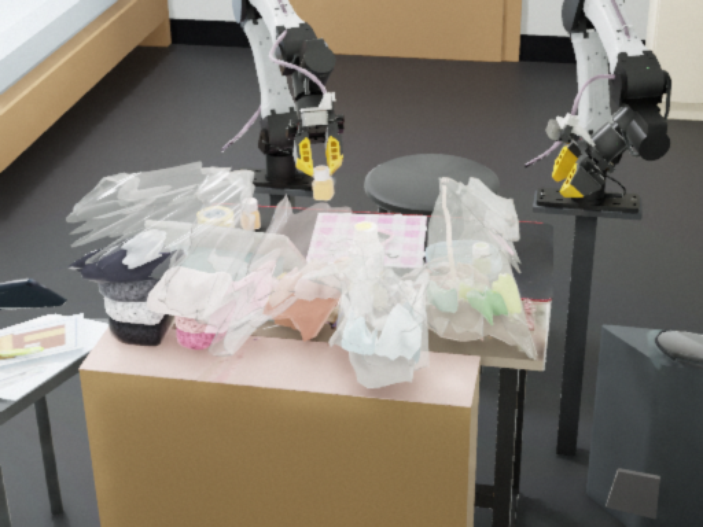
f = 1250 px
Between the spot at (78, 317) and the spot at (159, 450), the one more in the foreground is the spot at (159, 450).
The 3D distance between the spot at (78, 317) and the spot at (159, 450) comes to 0.48 meters.
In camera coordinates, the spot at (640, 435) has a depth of 2.41 meters.
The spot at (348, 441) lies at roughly 1.94 meters from the camera.
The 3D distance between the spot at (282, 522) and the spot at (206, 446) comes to 0.18 meters.
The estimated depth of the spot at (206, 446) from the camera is 2.00 meters.
